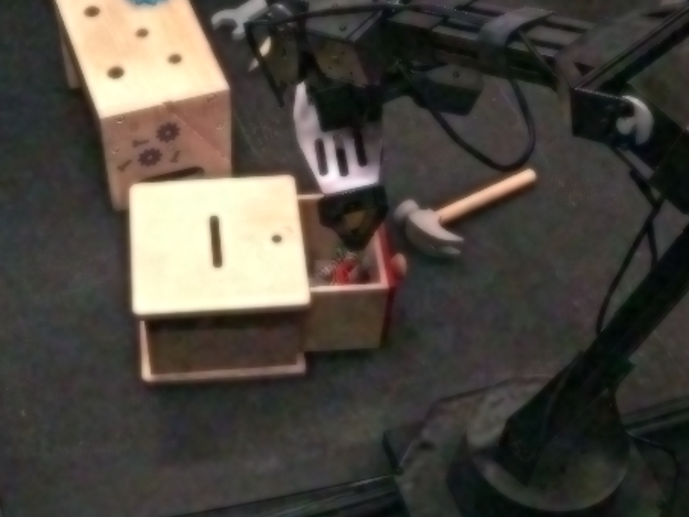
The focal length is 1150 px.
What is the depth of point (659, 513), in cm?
93.0
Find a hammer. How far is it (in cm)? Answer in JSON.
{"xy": [440, 241], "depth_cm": 110.4}
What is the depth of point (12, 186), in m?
1.187
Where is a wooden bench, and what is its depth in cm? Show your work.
Position in the image: (145, 69)
Edges: (85, 97), (215, 57)
Size in the image = √((215 - 85)² + (97 - 57)²) = 136 px
True size ≈ 13.5 cm
Distance = focal length · true size / size in the image = 1150 · 13.5 / 136 = 114.2 cm
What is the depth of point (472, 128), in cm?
122.4
